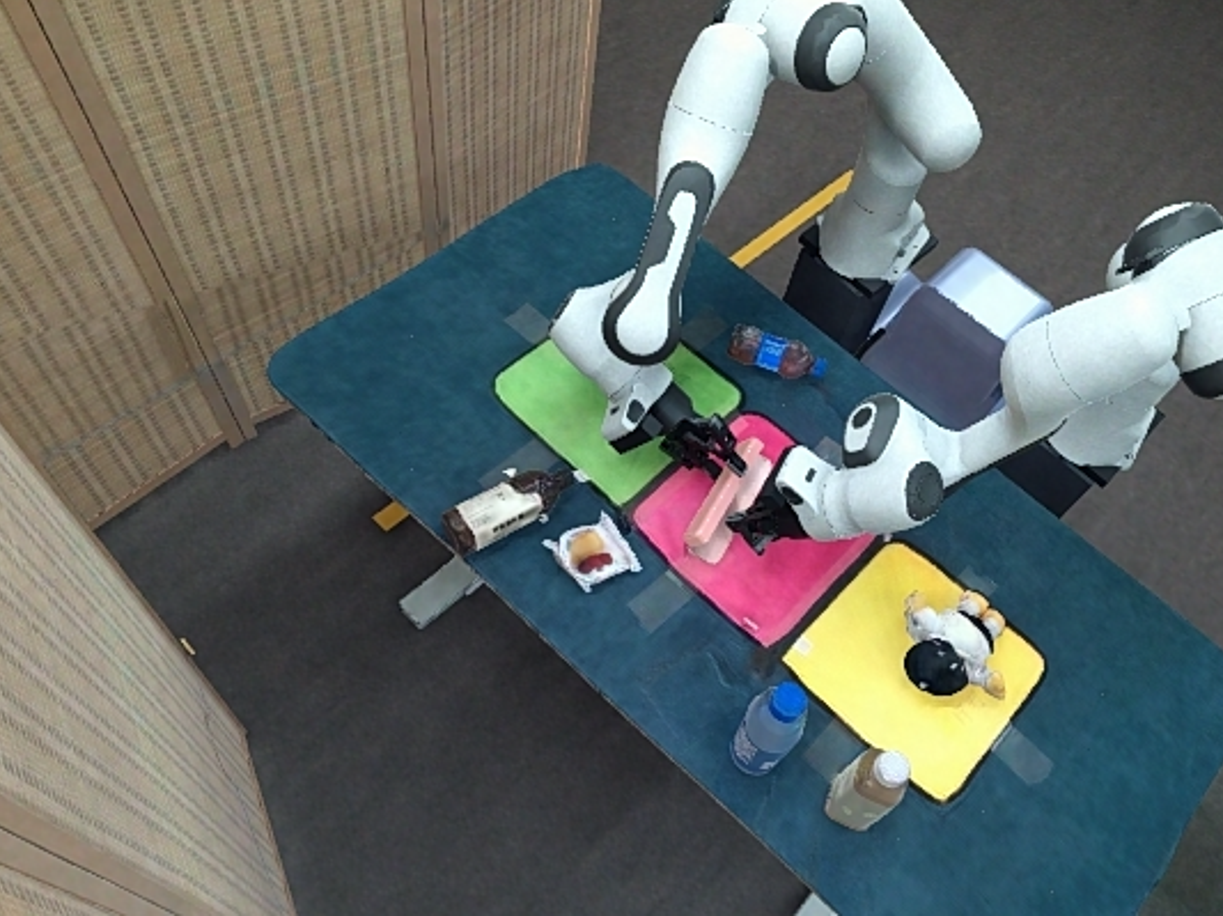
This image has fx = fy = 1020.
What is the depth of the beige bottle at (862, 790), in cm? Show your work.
True size ~ 6.9 cm
Endpoints: (844, 770), (884, 814)
Size in pixels = sqrt((884 - 844)**2 + (814 - 770)**2) = 59 px
Distance from the camera = focal length * true size / size in pixels = 1020 * 6.9 / 59 = 119.3 cm
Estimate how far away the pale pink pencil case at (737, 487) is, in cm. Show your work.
True size ~ 20.0 cm
Endpoints: (695, 557), (763, 444)
Size in pixels = sqrt((763 - 695)**2 + (557 - 444)**2) = 132 px
Distance from the camera = focal length * true size / size in pixels = 1020 * 20.0 / 132 = 154.5 cm
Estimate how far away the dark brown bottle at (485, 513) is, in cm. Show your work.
True size ~ 17.9 cm
Endpoints: (443, 532), (564, 478)
Size in pixels = sqrt((564 - 443)**2 + (532 - 478)**2) = 133 px
Distance from the camera = focal length * true size / size in pixels = 1020 * 17.9 / 133 = 137.3 cm
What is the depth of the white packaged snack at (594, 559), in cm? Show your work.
True size ~ 7.7 cm
Endpoints: (579, 528), (603, 578)
Size in pixels = sqrt((603 - 579)**2 + (578 - 528)**2) = 55 px
Distance from the camera = focal length * true size / size in pixels = 1020 * 7.7 / 55 = 142.8 cm
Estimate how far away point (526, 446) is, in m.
1.498
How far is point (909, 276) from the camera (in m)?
2.301
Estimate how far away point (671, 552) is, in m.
1.447
